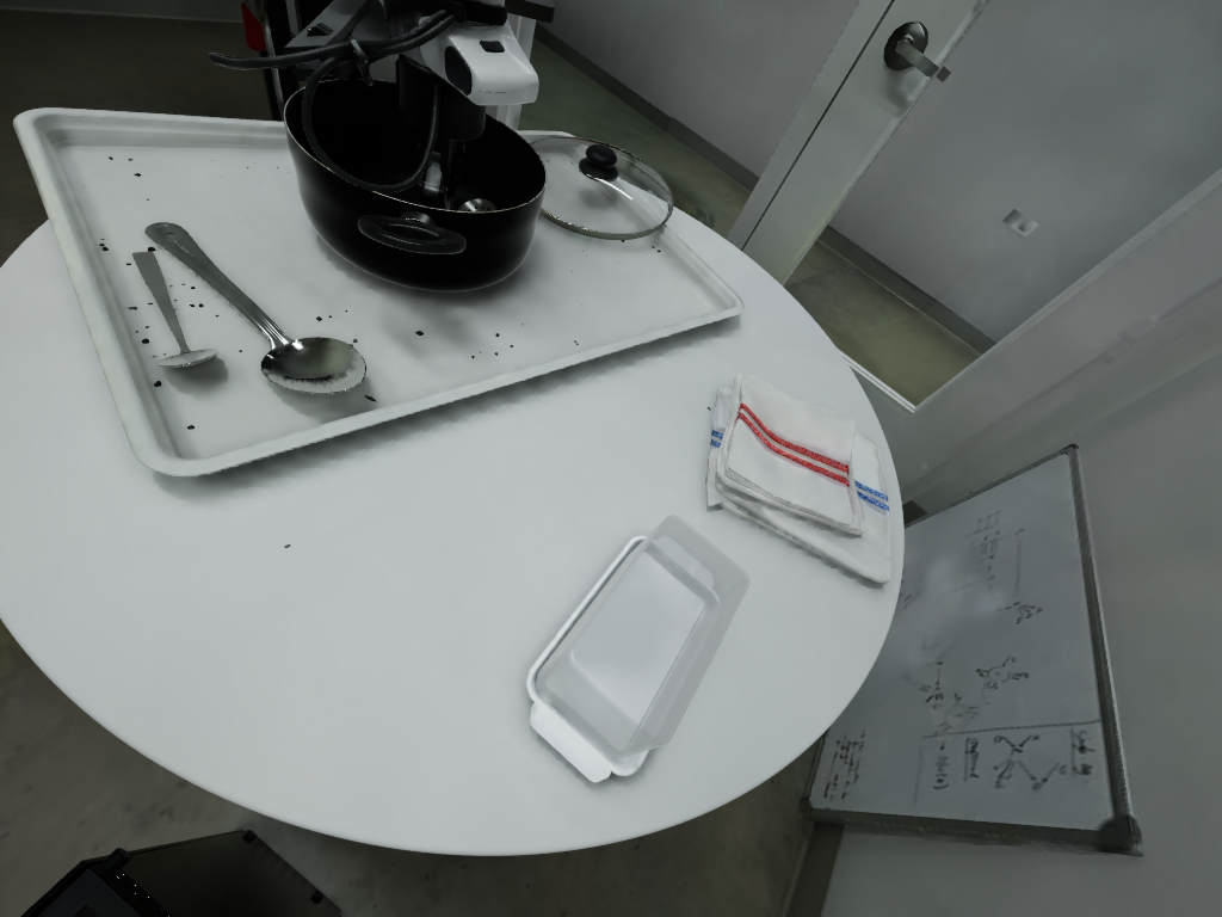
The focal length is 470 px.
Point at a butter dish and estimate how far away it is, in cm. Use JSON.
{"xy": [578, 744], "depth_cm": 29.9}
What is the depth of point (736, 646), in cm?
39.3
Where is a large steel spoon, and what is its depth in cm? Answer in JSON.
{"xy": [312, 363], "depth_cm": 40.7}
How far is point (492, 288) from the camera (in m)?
0.54
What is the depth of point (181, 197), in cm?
46.7
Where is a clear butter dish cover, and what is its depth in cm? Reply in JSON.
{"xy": [631, 641], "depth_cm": 28.6}
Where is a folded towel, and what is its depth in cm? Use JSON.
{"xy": [772, 437], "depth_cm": 50.0}
